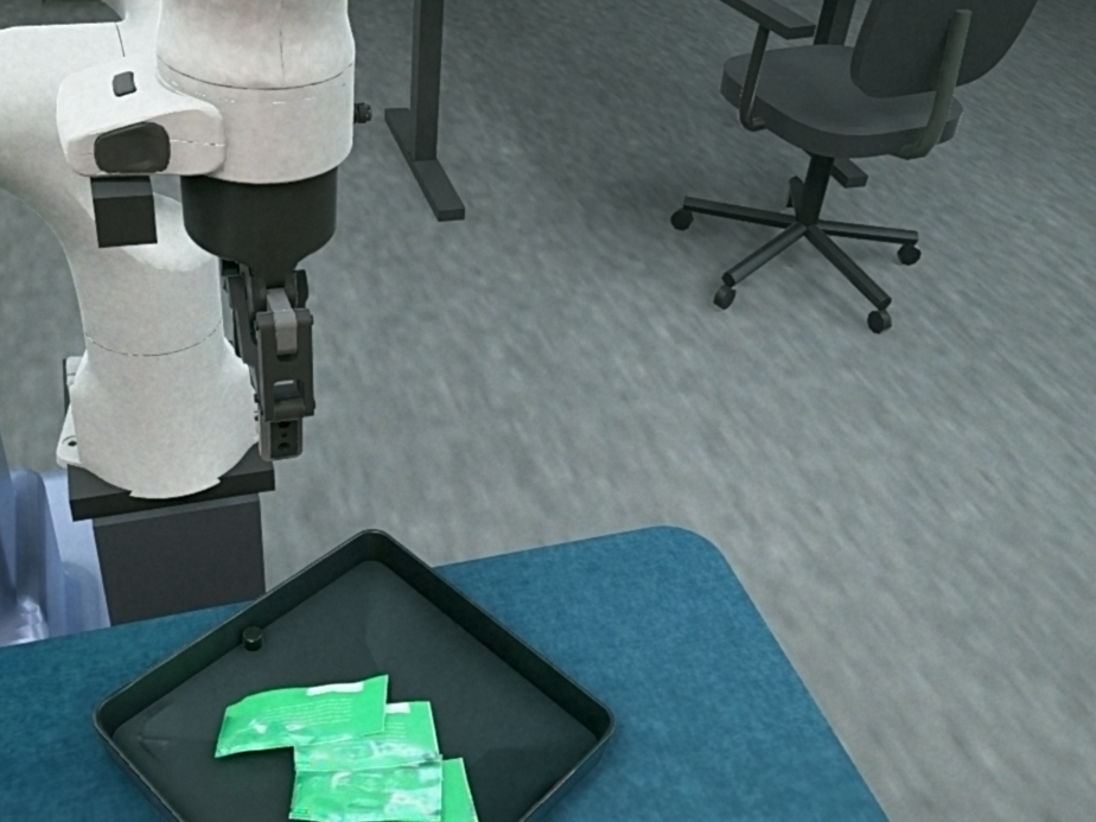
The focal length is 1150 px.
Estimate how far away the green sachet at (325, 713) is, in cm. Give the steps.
Actual span ≈ 11.7 cm
Endpoints: (221, 727), (385, 705)
Span in the image = √((385 − 221)² + (727 − 705)²) = 165 px
Distance from the camera = focal length × actual span / span in the image = 1150 × 11.7 / 165 = 81.5 cm
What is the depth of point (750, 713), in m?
0.90
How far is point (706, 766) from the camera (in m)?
0.85
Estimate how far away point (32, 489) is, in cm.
120.6
